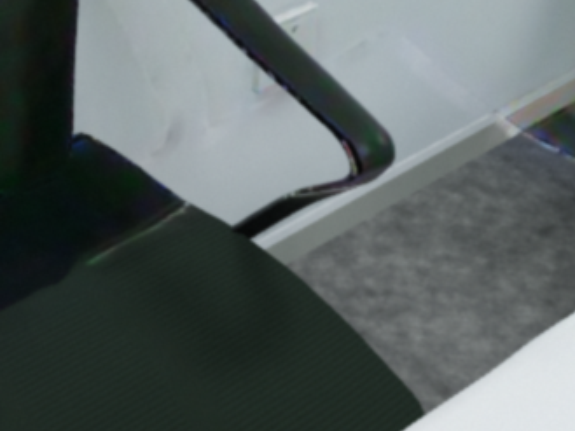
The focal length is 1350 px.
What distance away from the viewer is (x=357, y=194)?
1.81 metres

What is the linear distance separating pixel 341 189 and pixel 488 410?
1.537ft

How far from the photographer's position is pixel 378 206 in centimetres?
186.4

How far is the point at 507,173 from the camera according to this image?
196.4 cm

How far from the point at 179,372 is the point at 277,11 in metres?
0.64

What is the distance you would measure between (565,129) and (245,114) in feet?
2.22

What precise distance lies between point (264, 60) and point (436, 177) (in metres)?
0.96

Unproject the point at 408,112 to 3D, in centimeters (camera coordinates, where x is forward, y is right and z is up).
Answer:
(181.9, 16.0, 13.7)

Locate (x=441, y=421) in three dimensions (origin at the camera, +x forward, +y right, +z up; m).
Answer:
(0.566, 0.064, -0.086)

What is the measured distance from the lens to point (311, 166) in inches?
67.70

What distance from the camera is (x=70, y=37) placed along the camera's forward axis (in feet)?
3.50

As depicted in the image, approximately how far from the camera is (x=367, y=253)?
1.80 m

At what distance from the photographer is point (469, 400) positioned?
577mm

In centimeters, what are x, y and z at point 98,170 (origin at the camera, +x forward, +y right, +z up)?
(118.8, -16.7, 4.1)

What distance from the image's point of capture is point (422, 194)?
1912 mm

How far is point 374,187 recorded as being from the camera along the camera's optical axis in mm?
1833
